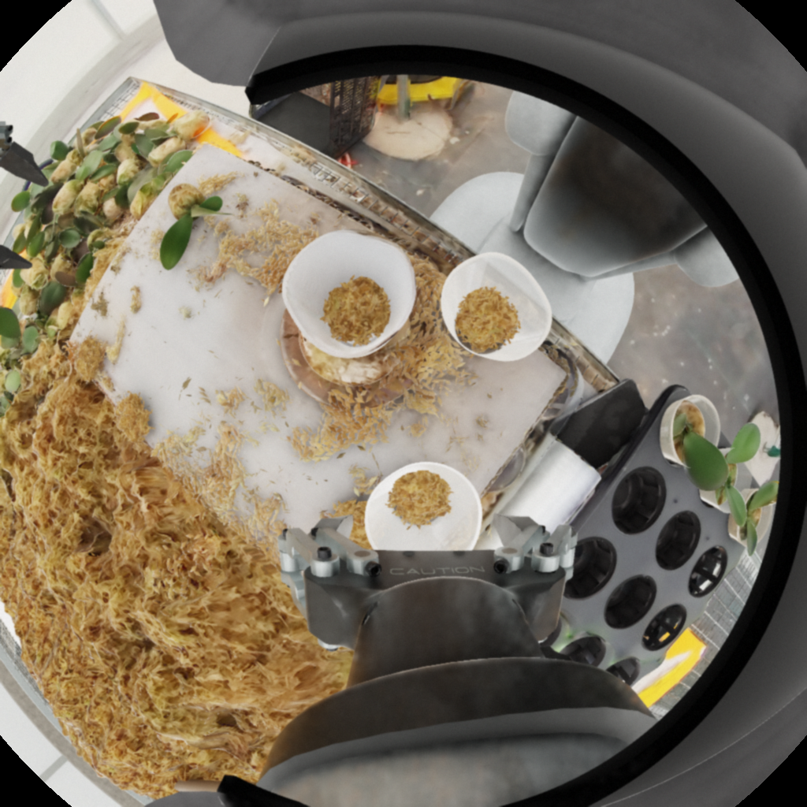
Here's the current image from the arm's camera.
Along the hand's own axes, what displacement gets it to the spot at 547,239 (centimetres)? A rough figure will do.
Right: 18 centimetres, up: 31 centimetres, forward: 20 centimetres.
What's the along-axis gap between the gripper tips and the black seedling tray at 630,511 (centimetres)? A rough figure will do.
About 13 centimetres.
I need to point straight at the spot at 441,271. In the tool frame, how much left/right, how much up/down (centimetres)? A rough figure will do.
Right: 3 centimetres, up: 22 centimetres.
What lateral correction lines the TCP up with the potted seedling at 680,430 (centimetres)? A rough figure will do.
Right: 27 centimetres.
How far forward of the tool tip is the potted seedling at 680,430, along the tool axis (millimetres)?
About 64 millimetres.
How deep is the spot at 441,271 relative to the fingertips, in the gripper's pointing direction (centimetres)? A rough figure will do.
About 13 centimetres.
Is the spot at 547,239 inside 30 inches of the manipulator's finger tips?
Yes.
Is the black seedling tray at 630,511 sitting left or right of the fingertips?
Right.
